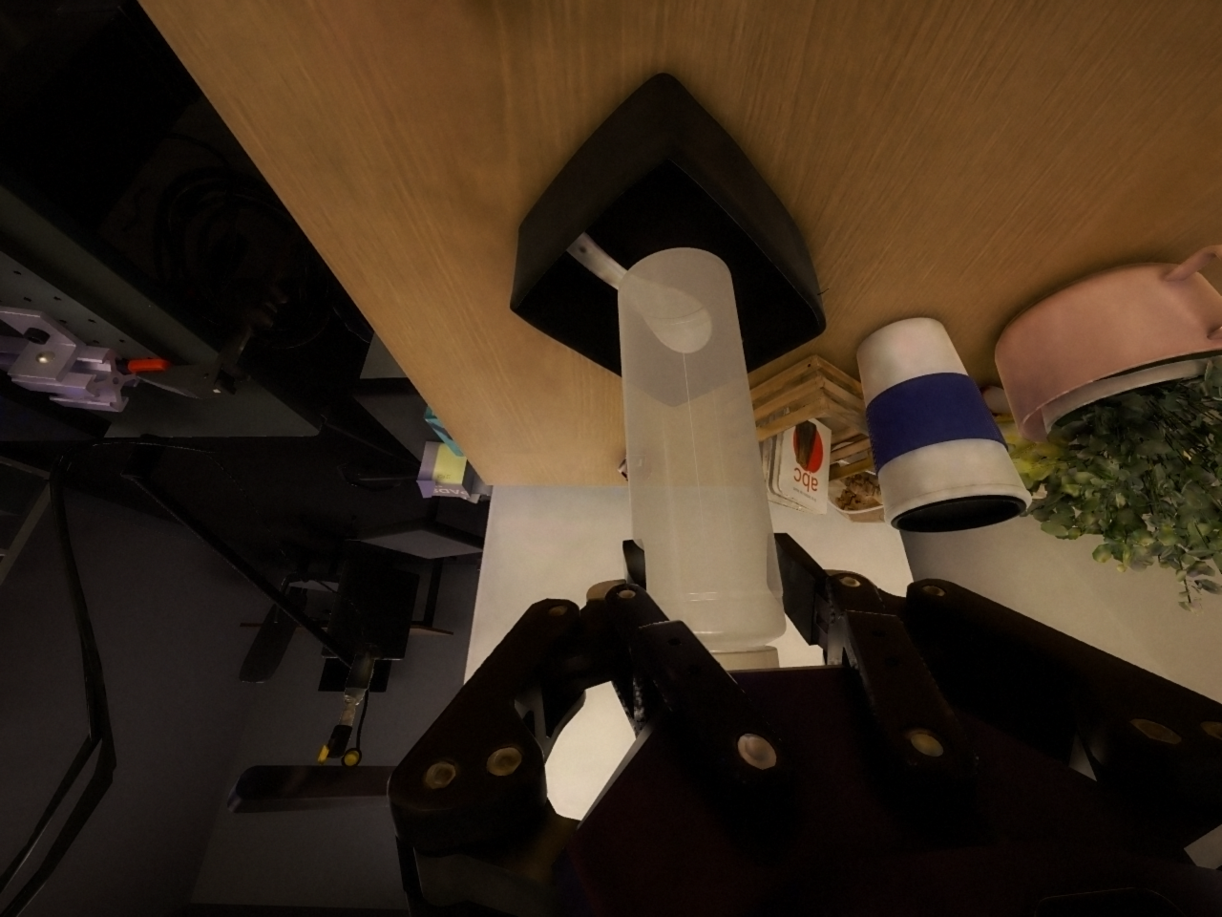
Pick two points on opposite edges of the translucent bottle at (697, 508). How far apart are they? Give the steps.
True span ≈ 14.7 cm
Opposite edges: (656, 252), (721, 652)
Apparent span = √((721 − 656)² + (652 − 252)²) = 405 px
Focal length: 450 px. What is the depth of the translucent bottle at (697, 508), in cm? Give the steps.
Depth = focal length × true span ÷ apparent span = 450 × 14.7 ÷ 405 = 16.3 cm
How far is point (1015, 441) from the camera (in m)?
0.443
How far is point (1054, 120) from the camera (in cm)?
23.9
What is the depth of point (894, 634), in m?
0.091
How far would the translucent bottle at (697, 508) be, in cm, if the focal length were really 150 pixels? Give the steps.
Depth = focal length × true span ÷ apparent span = 150 × 14.7 ÷ 405 = 5.4 cm
